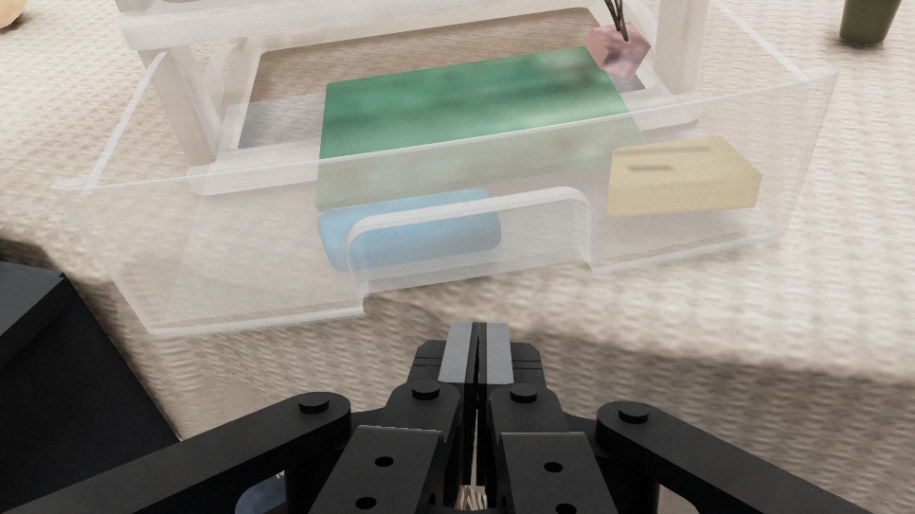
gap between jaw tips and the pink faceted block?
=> Approx. 17.9 centimeters
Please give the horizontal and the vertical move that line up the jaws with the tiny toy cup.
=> 17.5 centimeters right and 9.4 centimeters up
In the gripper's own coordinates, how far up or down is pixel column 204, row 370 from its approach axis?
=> 5.6 centimeters down
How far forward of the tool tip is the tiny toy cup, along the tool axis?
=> Approx. 18.2 centimeters
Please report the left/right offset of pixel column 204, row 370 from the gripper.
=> 12.4 centimeters left
